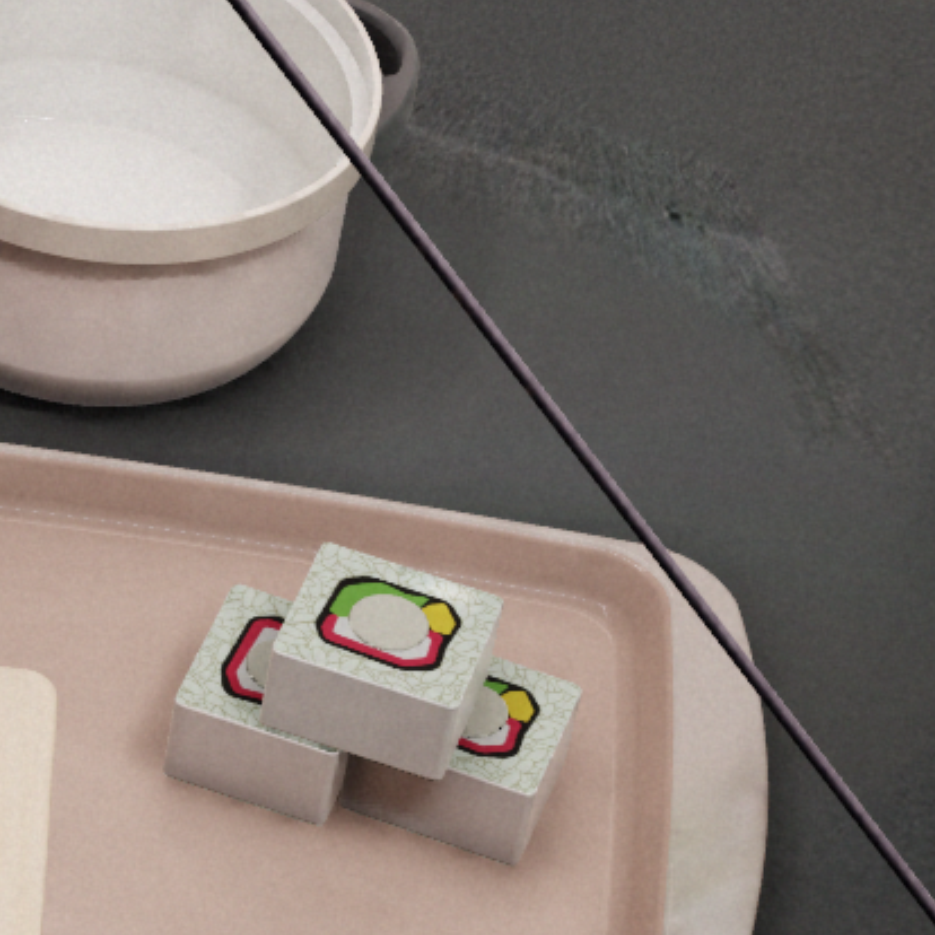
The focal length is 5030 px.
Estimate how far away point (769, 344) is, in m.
1.14
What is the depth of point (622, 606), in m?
1.06
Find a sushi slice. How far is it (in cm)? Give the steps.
Location: (346, 685)
Endpoints: (280, 628), (479, 693)
Span in the image = sqrt((479 - 280)^2 + (693 - 628)^2) = 209 px
True span: about 4.3 cm
Depth = focal length * true span / span in the image = 5030 * 4.3 / 209 = 103.5 cm
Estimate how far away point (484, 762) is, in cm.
99.8
